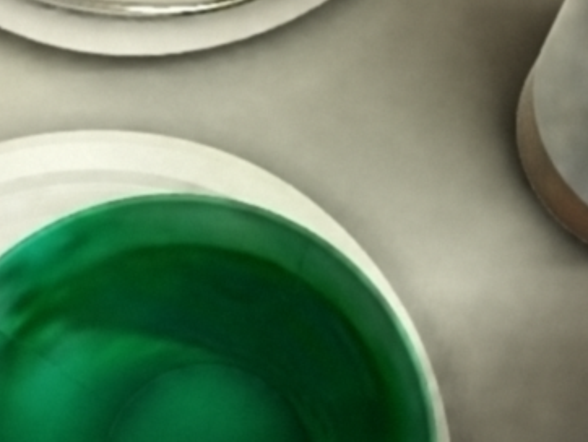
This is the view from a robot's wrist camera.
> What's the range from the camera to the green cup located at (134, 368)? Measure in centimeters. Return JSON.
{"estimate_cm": 18.8}
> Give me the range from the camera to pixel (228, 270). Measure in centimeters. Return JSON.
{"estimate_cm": 15.4}
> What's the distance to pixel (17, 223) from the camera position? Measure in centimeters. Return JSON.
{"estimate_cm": 22.7}
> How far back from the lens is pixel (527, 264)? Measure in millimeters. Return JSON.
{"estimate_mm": 233}
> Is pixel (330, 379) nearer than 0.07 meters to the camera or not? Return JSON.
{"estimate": false}
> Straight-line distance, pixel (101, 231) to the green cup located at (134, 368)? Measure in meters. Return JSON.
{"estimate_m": 0.060}
